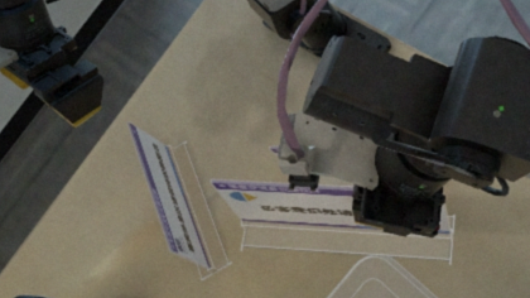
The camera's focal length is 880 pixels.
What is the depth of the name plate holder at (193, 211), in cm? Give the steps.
True span ~ 20.6 cm
Opposite edges: (156, 138), (208, 276)
Span in the image = sqrt((208 - 156)**2 + (276 - 138)**2) = 147 px
Distance from the camera = focal length * true span / span in the image = 880 * 20.6 / 147 = 123.3 cm
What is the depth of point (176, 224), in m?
1.124
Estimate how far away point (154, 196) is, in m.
1.109
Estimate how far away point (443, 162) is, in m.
0.527
